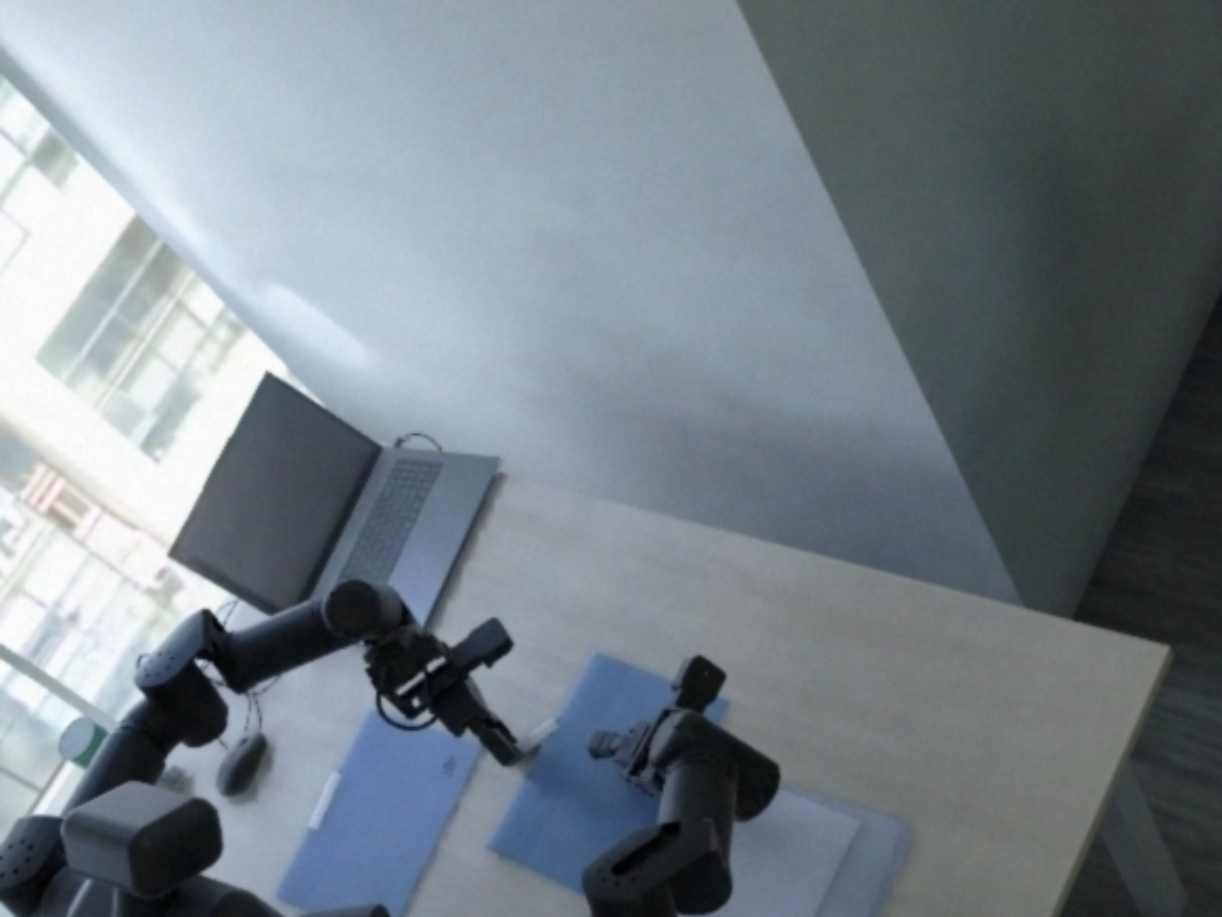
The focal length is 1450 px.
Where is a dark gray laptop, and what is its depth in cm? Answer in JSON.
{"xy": [256, 518], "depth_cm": 235.9}
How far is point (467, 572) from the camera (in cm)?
224.9
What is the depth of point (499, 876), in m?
1.931
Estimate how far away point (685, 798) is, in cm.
145.4
